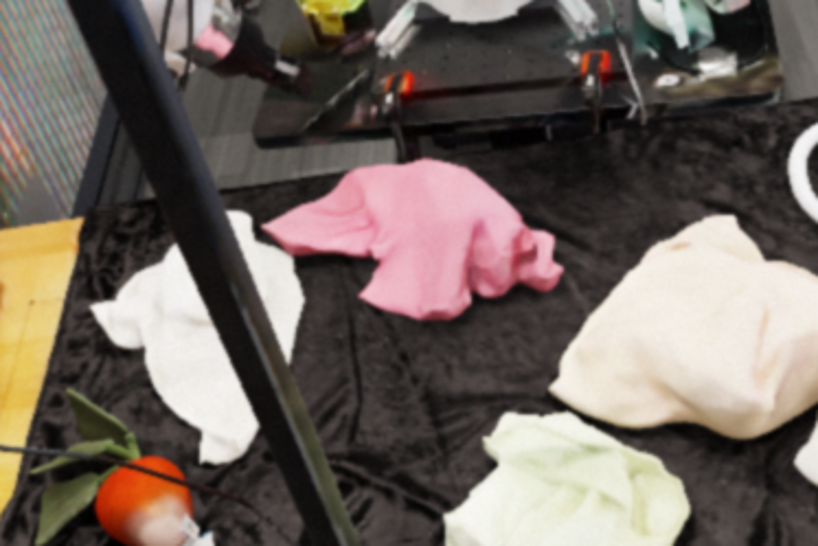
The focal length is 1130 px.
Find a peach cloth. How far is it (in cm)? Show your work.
Location: (700, 351)
Edge pixels: (616, 286), (797, 416)
Size in the image = √((797 − 616)² + (416 − 286)²) = 223 px
Physical size ≈ 18.1 cm
Depth = focal length × physical size / size in the image = 1130 × 18.1 / 223 = 91.7 cm
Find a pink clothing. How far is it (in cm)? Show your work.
Location: (426, 244)
Edge pixels: (376, 306), (464, 167)
Size in the image = √((464 − 376)² + (306 − 167)²) = 165 px
Physical size ≈ 17.0 cm
Depth = focal length × physical size / size in the image = 1130 × 17.0 / 165 = 116.4 cm
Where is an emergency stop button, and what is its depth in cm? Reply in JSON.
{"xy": [354, 27], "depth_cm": 143.7}
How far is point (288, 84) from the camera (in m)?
1.239
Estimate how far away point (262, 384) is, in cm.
65.5
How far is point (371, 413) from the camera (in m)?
1.015
